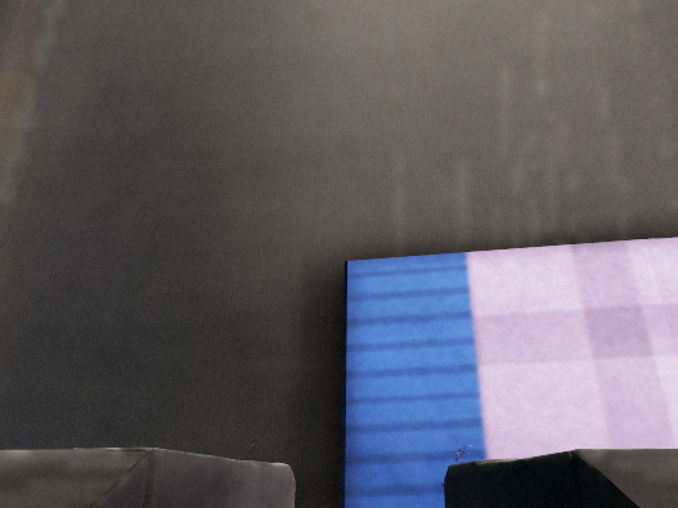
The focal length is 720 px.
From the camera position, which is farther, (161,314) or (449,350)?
(161,314)

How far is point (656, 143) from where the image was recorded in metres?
0.209

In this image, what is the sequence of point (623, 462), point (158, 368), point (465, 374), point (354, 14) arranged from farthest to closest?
point (354, 14)
point (158, 368)
point (465, 374)
point (623, 462)

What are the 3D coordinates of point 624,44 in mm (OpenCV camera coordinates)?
(95, -70, 233)

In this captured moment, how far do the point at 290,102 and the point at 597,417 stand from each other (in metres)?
0.142

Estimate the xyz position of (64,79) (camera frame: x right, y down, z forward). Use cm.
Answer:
(-10.0, -6.4, 26.5)

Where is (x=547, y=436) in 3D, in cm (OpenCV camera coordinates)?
(4.7, 4.1, 15.9)

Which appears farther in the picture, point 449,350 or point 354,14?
point 354,14

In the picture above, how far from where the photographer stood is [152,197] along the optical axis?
22.9 centimetres

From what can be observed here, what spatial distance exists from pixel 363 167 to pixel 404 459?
0.312 feet

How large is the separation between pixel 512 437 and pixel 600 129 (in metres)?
0.105

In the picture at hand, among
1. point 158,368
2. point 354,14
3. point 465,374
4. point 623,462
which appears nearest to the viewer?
point 623,462

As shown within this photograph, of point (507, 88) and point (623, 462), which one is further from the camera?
point (507, 88)

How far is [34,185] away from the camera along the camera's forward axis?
0.238 m

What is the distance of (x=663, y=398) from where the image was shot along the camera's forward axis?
16.0 cm

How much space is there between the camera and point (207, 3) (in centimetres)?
27.9

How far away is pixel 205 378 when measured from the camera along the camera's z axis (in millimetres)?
192

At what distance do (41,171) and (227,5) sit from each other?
0.311 feet

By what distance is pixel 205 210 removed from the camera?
0.732ft

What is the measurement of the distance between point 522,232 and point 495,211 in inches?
0.41

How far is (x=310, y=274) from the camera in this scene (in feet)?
0.670

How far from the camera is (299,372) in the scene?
0.188 meters

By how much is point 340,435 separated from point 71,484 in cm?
11.4
